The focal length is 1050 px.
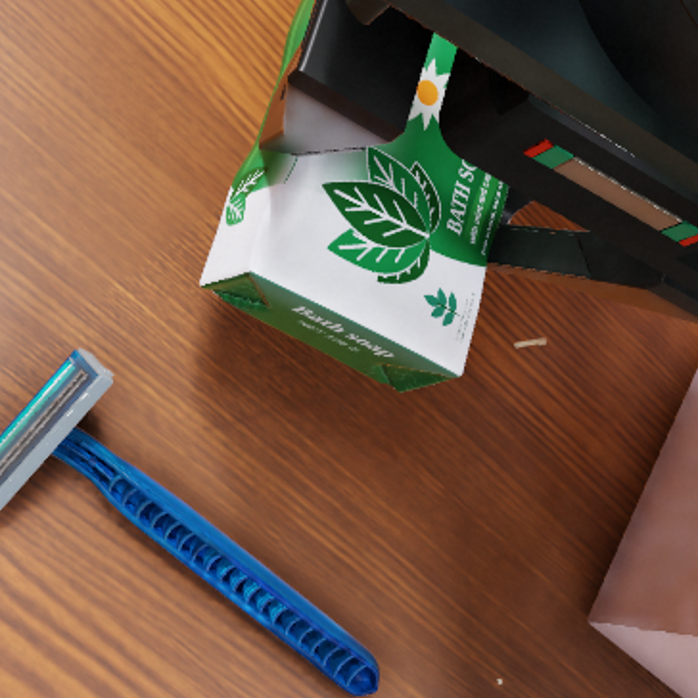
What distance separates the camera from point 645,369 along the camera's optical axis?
33.7 centimetres

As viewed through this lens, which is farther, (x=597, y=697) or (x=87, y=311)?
(x=597, y=697)

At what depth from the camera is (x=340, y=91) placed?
158 mm

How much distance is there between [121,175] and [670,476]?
0.607 feet

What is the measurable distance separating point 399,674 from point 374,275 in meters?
0.119

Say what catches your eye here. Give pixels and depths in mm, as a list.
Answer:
- blue razor [236, 578]: 254 mm

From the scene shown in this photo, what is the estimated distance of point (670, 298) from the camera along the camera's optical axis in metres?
0.191

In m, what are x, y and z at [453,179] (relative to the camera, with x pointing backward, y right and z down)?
(-0.234, 0.023, -0.038)

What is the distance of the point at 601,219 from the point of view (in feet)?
0.568

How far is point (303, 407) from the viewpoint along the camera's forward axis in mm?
278

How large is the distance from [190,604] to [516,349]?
0.123 metres

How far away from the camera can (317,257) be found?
0.708 feet

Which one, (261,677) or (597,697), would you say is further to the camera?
(597,697)

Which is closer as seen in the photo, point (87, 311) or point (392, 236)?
point (392, 236)

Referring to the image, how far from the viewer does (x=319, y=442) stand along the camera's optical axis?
279mm

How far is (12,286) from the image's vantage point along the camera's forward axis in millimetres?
246

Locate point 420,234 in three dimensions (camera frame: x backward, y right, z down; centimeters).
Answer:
(-22.7, 1.5, -2.5)

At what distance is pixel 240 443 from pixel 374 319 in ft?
0.216
